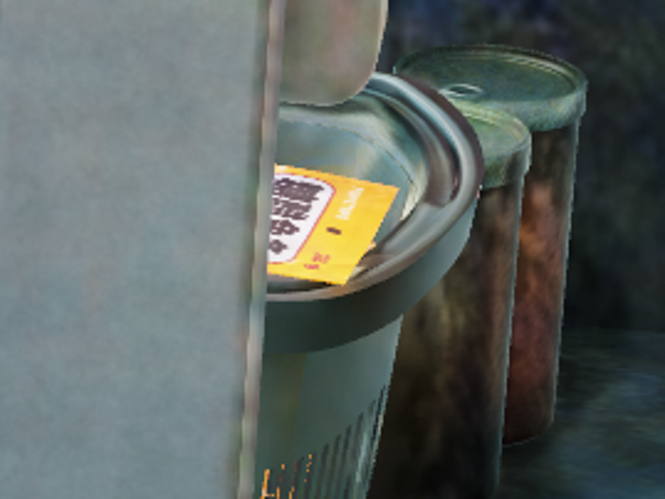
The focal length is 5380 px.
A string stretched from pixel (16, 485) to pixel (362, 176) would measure 0.67 meters.
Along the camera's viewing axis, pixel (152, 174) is 1.98 meters out.
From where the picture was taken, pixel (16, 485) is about 2.02 meters away.
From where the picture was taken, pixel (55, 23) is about 1.96 meters away.
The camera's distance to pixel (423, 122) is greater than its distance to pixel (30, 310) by 0.63 meters.
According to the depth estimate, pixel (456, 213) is 2.49 meters from the camera.
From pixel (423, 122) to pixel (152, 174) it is 0.66 meters.
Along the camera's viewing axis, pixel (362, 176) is 2.66 meters out.
